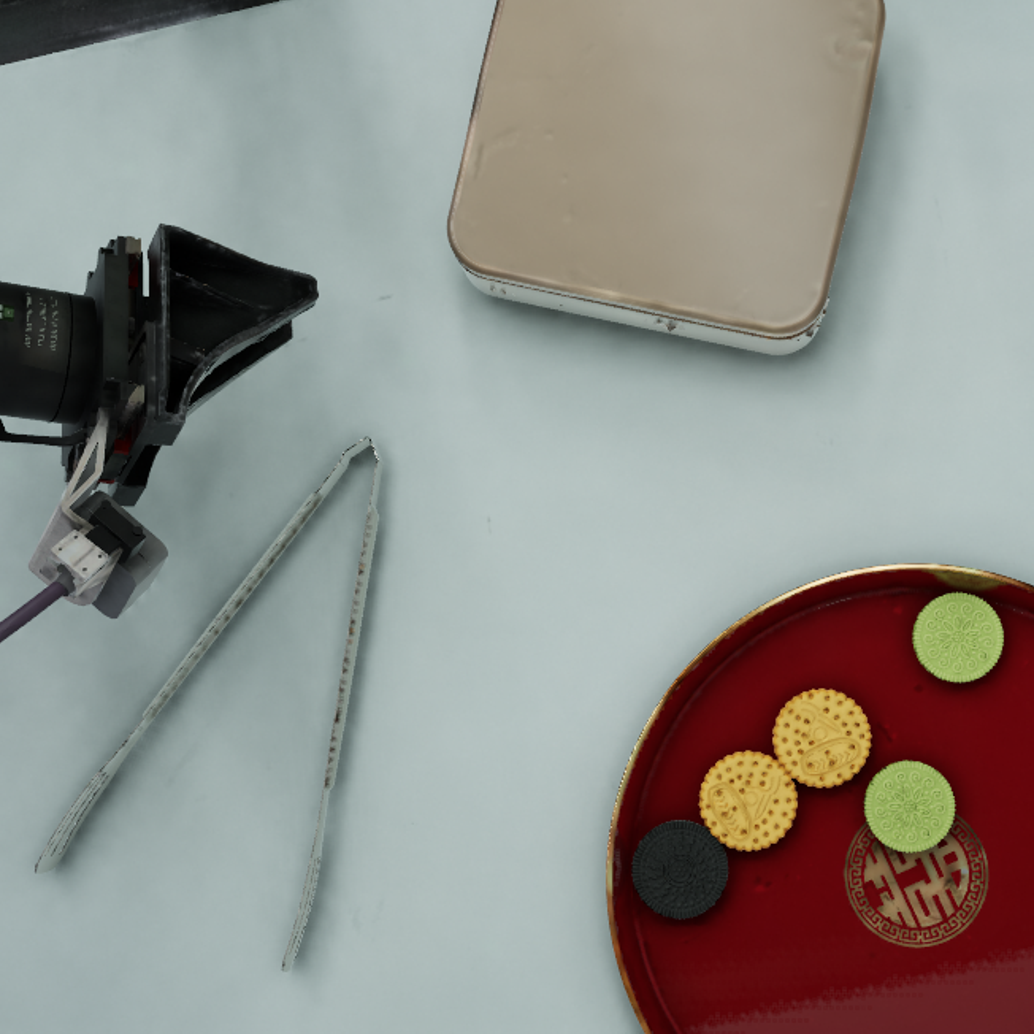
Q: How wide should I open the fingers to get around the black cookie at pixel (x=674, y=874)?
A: 1.8 inches
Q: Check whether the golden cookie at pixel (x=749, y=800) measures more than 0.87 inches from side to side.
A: Yes
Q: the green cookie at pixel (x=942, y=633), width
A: 1.7 inches
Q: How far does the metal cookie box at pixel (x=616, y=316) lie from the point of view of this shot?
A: 43.9 inches
